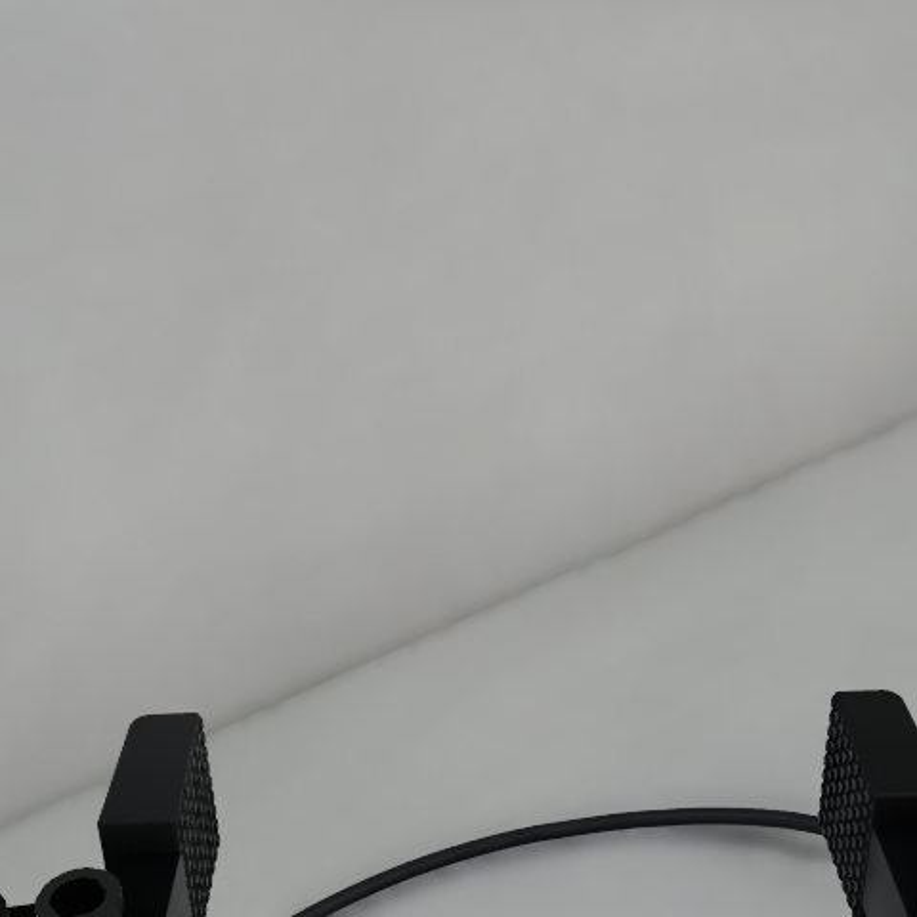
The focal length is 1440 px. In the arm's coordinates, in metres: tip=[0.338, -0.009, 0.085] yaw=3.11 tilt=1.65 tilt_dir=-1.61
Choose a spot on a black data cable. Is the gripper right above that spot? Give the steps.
Black data cable: at (717, 818)
Where the gripper would land: below the picture
Error right in the picture ≈ 0.029 m
Error up in the picture ≈ 0.179 m
Picture right, in the arm's axes = (cos(yaw), sin(yaw)) = (cos(3.11), sin(3.11)) = (-1.000, 0.032)
Picture up, in the arm's axes = (-sin(yaw), cos(yaw)) = (-0.032, -1.000)
Move = error right * picture right + error up * picture up = 0.029 * (-1.000, 0.032) + 0.179 * (-0.032, -1.000) = (-0.035, -0.178) m
New position = tip + move = (0.338, -0.009) + (-0.035, -0.178) = (0.303, -0.187) m
Distance to move = sqrt((-0.035)^2 + (-0.178)^2) = 0.181 m
Lined up (within 0.02 m)? 0.181 >= 0.02, so no
